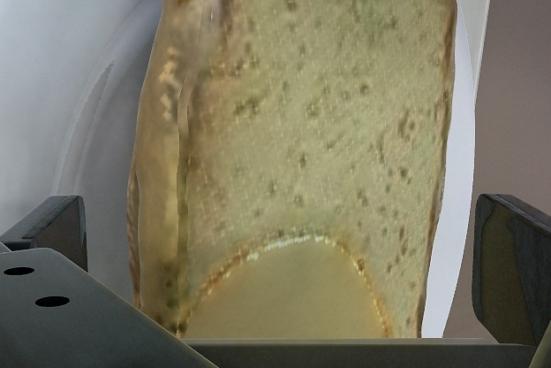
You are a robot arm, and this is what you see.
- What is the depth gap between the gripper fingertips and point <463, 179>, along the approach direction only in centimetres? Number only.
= 16
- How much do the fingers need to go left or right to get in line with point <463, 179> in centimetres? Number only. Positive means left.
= -8
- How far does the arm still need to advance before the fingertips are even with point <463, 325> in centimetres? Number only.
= 24
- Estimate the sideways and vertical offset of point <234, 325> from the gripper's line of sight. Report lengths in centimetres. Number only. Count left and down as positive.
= (+1, +2)
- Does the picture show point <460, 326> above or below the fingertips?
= below
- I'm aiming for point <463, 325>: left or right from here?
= right
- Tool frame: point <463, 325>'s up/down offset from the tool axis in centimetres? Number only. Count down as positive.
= +10
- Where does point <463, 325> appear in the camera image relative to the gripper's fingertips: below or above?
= below
